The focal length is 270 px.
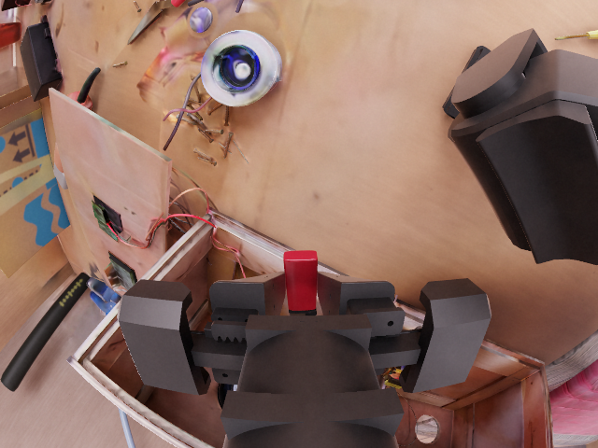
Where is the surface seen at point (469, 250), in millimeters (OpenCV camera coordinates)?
(190, 30, 259)

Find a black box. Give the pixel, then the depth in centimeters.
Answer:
[43,59], 27.0 centimeters

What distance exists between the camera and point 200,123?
28.3cm

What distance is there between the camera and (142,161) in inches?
9.84

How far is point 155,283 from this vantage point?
122 millimetres

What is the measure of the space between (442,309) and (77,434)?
112.1 centimetres

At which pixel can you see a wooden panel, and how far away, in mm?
(132, 175), 271 mm

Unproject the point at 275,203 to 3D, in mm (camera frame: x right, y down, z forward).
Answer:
(-28, -24, 317)

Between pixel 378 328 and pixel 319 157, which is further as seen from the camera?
pixel 319 157

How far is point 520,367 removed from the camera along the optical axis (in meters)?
0.311

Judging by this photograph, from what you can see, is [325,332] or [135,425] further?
[135,425]

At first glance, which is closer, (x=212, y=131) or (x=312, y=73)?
(x=312, y=73)

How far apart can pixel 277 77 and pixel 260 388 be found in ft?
0.764

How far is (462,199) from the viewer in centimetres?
23.3

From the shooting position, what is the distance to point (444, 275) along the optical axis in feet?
0.950

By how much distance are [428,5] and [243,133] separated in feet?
0.730

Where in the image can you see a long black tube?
(55, 312)

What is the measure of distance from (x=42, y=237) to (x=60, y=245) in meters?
0.367

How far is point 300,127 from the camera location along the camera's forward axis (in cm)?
25.3

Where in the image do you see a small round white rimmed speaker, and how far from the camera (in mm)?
(244, 77), 214 mm

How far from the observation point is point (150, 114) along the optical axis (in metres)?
0.302
